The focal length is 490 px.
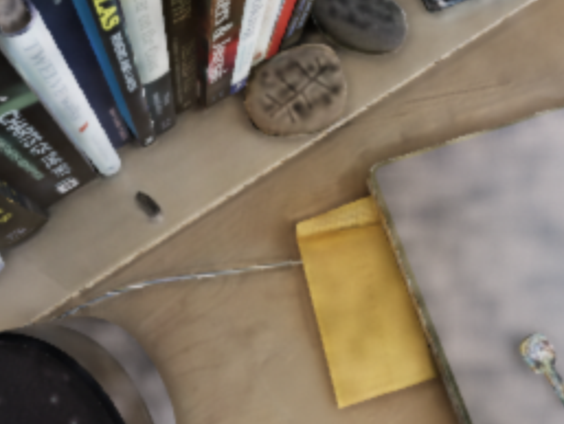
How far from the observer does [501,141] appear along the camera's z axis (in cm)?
40.5

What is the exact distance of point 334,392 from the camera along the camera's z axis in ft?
1.217

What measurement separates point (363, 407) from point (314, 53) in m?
0.269

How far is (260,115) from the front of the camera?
0.375 metres

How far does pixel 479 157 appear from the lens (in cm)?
40.0

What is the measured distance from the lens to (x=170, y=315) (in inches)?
14.17

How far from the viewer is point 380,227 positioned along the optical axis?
15.43 inches

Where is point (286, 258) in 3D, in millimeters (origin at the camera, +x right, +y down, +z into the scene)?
(2, 34, 381)

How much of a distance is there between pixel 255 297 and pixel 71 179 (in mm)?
156

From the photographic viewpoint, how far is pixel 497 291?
384 millimetres

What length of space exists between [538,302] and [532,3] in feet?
0.881

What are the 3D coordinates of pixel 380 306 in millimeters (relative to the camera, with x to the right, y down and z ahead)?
(72, 69, 381)

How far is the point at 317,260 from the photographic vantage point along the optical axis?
379mm

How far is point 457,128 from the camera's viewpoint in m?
0.422

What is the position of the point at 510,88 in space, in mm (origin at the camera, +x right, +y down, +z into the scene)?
(197, -108, 437)

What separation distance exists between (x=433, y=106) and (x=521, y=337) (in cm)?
19.0
